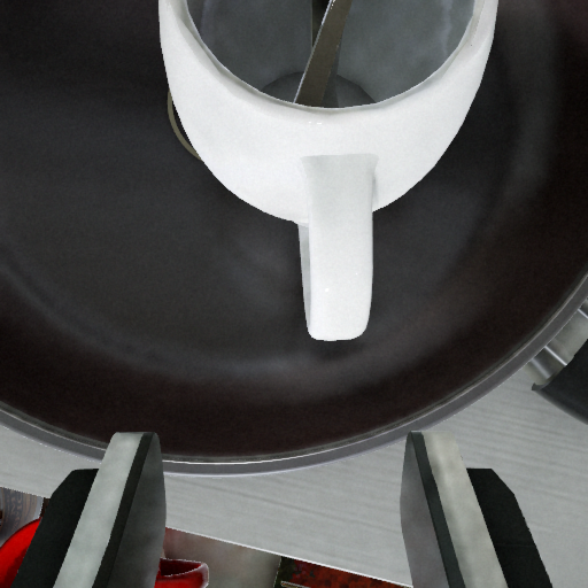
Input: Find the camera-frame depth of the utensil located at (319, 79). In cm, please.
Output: 21.4 cm or so.
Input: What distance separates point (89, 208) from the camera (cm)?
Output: About 27.7 cm from the camera.
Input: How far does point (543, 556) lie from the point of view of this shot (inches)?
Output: I'd estimate 10.1 in.
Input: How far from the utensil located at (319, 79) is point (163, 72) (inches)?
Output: Somewhere around 4.1 in.
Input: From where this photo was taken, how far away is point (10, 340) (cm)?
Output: It's about 24.7 cm away.
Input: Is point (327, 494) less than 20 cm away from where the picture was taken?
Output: No
